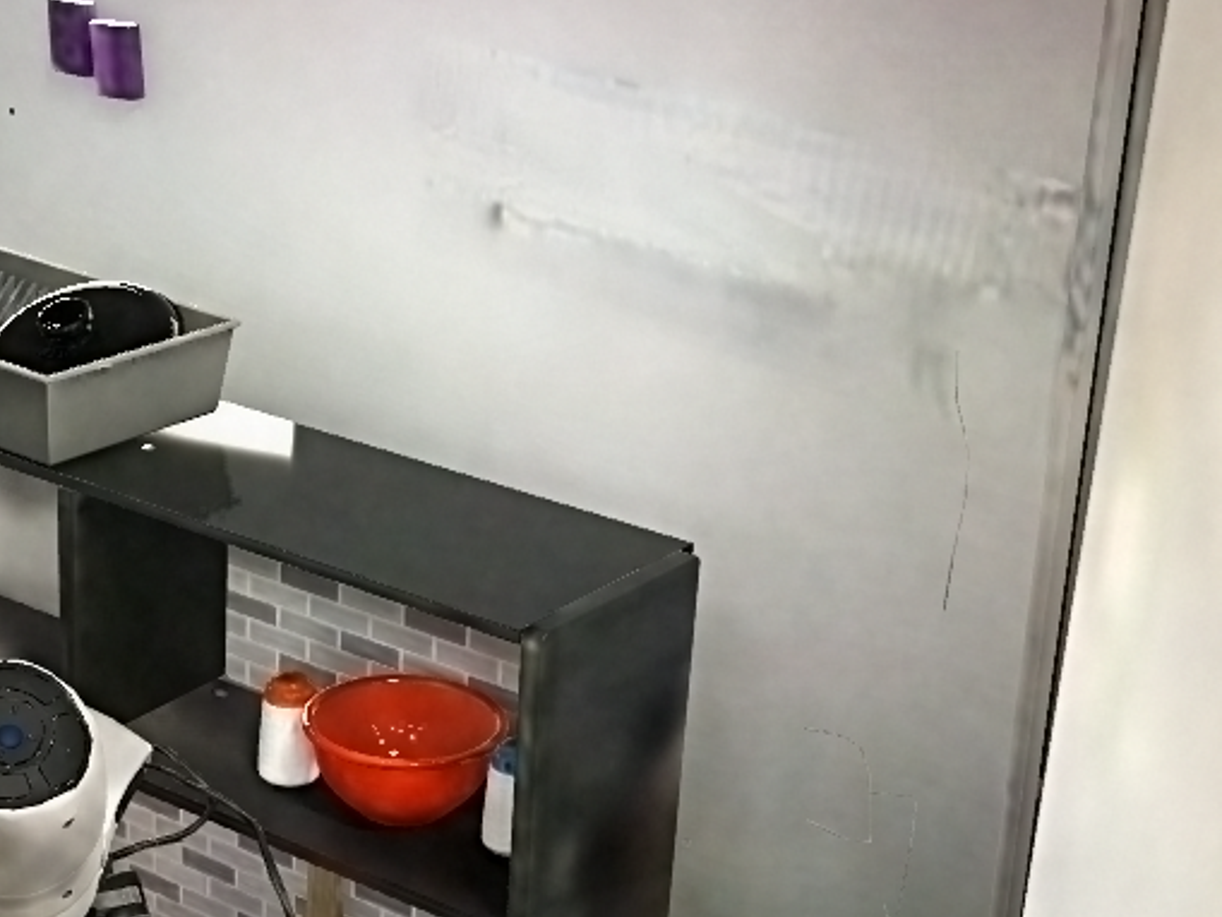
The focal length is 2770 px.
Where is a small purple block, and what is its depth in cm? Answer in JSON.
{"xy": [116, 39], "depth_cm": 191.2}
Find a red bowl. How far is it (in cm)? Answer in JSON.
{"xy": [418, 769], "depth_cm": 141.4}
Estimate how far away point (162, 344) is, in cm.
149.8
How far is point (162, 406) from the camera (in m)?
1.523
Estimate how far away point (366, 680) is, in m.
1.502
